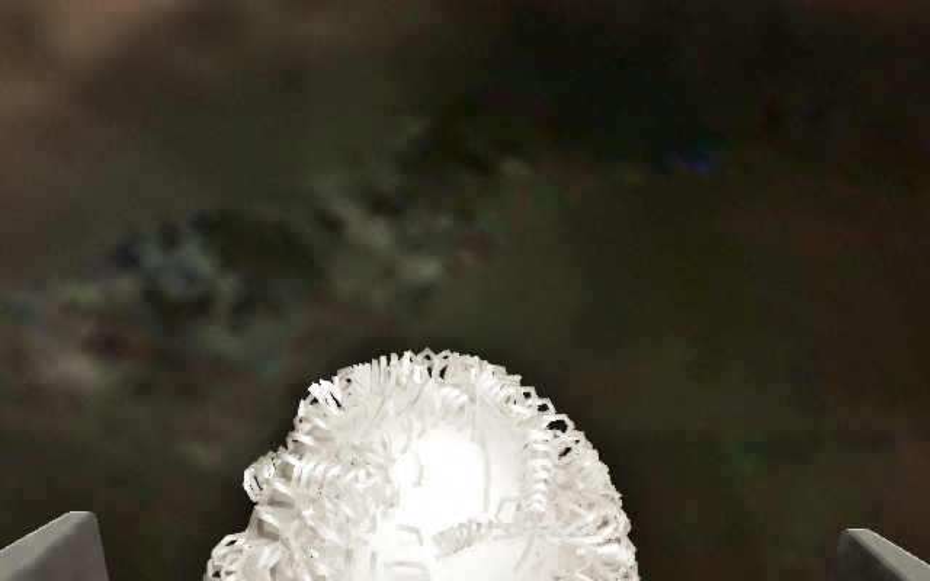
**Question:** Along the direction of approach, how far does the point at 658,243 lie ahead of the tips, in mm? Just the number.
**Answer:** 52

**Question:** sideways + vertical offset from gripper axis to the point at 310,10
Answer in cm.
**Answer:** left by 2.7 / up by 4.9

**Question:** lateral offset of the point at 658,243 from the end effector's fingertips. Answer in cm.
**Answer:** right by 3.0

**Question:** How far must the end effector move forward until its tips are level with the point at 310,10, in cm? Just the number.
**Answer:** 8.0

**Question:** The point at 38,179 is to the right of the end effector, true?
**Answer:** No.

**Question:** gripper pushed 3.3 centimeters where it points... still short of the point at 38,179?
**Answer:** Yes.

